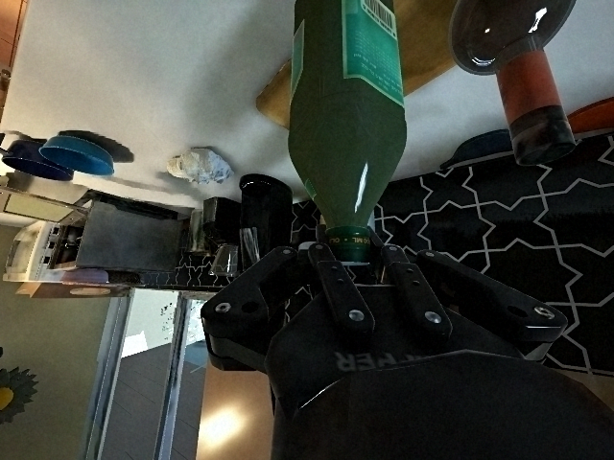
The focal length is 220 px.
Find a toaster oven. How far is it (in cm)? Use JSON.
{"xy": [121, 241], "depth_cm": 78.4}
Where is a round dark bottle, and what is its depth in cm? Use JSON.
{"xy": [476, 34], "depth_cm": 19.9}
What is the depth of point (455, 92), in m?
0.342
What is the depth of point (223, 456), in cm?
35.4
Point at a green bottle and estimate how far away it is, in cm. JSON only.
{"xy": [334, 78], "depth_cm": 13.3}
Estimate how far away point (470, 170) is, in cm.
53.2
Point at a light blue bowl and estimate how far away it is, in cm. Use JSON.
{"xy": [63, 156], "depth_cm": 50.0}
